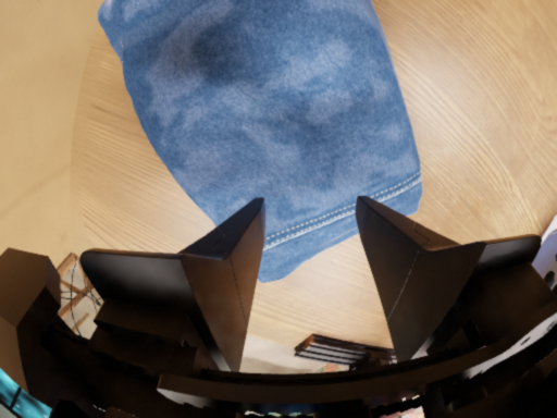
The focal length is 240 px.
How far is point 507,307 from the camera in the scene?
30 mm

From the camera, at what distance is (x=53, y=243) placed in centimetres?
22.7

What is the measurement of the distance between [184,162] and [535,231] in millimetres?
529

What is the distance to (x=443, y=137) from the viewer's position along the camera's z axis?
0.19 meters

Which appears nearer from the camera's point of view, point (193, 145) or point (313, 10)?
point (313, 10)

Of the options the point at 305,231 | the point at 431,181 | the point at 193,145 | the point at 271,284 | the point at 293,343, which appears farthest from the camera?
the point at 293,343

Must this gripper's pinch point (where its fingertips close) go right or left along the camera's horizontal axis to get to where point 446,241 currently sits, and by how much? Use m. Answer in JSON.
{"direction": "right", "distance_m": 0.036}

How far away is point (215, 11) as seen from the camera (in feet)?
0.33

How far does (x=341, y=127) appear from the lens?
149mm

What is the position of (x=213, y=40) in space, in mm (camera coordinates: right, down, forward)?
(-37, -96, 110)

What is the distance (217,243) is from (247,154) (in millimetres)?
103

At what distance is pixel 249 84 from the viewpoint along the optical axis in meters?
0.13

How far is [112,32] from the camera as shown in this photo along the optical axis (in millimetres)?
108

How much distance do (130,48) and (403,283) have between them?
0.20 m

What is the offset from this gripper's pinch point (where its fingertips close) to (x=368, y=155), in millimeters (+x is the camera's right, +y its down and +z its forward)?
(50, -38, 52)

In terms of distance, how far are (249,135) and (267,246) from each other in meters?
0.09

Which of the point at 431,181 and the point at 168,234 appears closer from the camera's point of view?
the point at 431,181

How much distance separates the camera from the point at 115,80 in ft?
0.57

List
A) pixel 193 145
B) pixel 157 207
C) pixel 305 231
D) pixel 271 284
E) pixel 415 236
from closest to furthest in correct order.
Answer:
pixel 415 236, pixel 193 145, pixel 305 231, pixel 157 207, pixel 271 284

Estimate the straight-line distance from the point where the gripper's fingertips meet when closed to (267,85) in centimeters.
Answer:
8.0

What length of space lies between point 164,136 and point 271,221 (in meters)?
0.10

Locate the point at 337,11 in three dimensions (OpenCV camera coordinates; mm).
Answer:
(36, -119, 107)

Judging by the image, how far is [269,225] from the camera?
0.603ft

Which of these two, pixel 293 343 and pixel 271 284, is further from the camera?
pixel 293 343

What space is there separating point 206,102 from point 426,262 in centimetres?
14.2

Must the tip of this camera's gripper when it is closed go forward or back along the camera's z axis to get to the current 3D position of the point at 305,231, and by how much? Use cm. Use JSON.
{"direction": "forward", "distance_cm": 7.6}

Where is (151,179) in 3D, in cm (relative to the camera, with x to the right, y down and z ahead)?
(-13.2, -3.1, 22.5)
